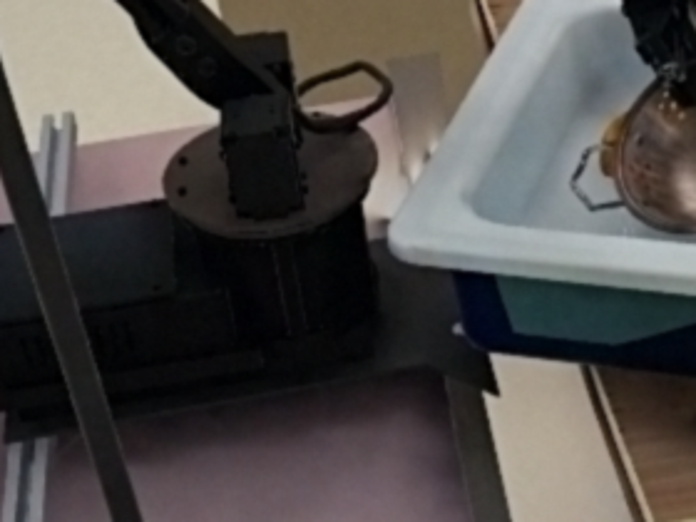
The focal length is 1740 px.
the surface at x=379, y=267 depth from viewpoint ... 94 cm
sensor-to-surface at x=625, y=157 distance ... 81 cm
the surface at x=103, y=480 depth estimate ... 67 cm
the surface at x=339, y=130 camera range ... 86 cm
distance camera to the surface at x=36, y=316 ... 83 cm
